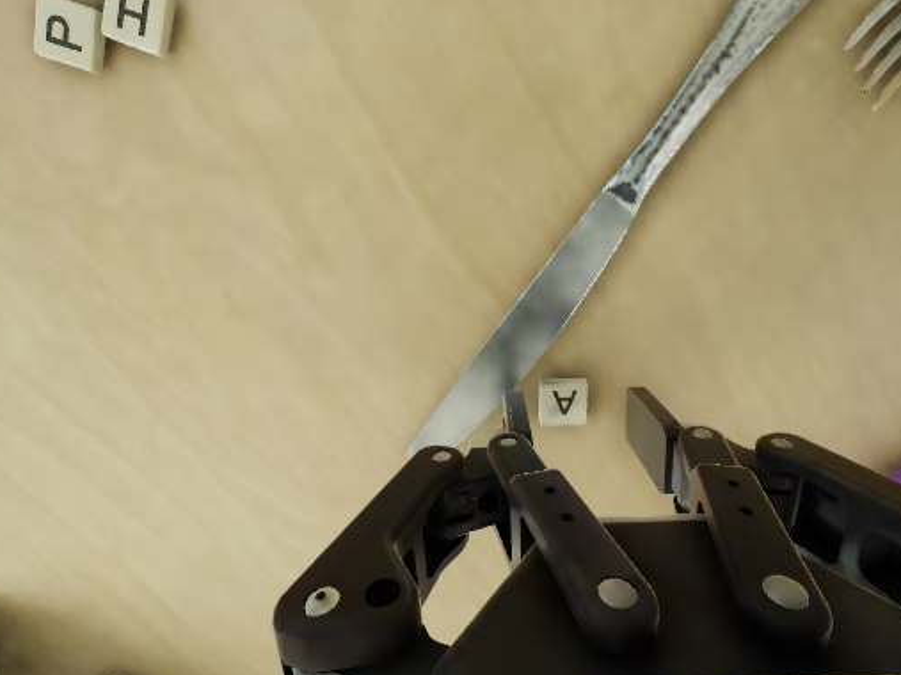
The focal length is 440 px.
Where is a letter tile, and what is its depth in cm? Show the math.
Location: (569, 411)
Edges: (538, 401), (586, 401)
Size in the image = 586 - 538 = 48 px
Real size ≈ 1.9 cm
Distance from the camera = focal length × real size / size in the image = 440 × 1.9 / 48 = 17.4 cm
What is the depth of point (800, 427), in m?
0.18
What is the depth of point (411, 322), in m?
0.17
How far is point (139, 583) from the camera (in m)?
0.20
